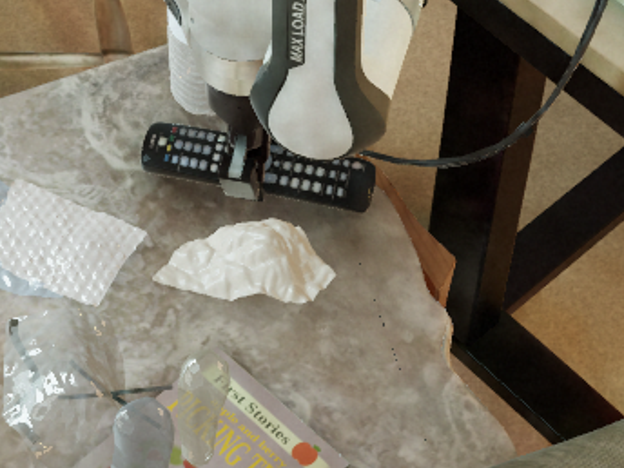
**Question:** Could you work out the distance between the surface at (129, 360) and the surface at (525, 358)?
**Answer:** 0.65 metres

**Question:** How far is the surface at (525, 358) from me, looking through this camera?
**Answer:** 2.15 metres

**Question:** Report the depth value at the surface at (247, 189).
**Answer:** 1.60 metres

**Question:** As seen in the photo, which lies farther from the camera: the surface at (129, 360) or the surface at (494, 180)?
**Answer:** The surface at (494, 180)

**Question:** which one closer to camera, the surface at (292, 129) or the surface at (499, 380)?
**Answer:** The surface at (292, 129)

